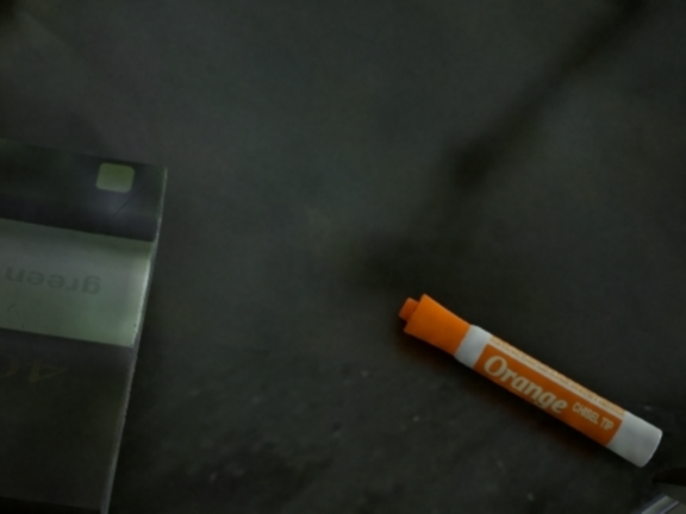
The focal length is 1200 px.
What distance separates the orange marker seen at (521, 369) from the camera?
Approx. 19.7 inches

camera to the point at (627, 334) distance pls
Approx. 21.2 inches

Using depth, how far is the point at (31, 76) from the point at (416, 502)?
Approx. 10.2 inches

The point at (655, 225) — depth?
Approx. 22.4 inches

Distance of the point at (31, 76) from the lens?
Approx. 21.6 inches

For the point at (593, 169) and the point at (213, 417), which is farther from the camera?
The point at (593, 169)

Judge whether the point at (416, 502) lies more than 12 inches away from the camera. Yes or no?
Yes

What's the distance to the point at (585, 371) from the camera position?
Approx. 20.7 inches

